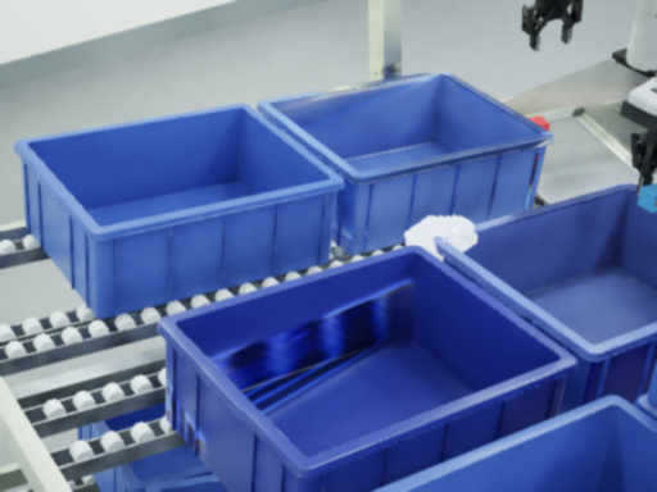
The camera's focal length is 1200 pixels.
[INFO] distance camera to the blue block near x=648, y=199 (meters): 2.01
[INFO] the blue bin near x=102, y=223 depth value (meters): 2.21
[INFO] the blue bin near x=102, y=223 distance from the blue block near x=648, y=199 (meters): 0.97
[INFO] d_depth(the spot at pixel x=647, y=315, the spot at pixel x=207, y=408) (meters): 0.48
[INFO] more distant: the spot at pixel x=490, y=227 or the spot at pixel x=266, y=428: spot at pixel x=490, y=227
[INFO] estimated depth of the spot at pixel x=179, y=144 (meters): 2.28
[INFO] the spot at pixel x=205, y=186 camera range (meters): 2.36
